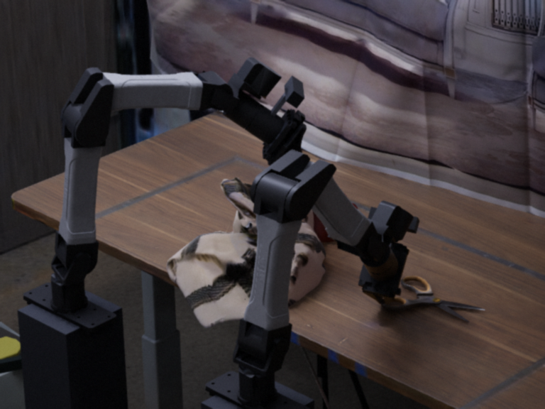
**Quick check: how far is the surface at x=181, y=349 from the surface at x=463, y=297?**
5.6ft

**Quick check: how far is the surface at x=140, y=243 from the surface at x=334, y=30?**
2.2ft

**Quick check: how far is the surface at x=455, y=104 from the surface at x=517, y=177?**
0.6ft

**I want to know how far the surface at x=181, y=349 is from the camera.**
18.8ft

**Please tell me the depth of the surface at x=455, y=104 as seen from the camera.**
14.5ft

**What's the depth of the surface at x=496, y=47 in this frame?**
14.1ft

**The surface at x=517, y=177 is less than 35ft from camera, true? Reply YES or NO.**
YES

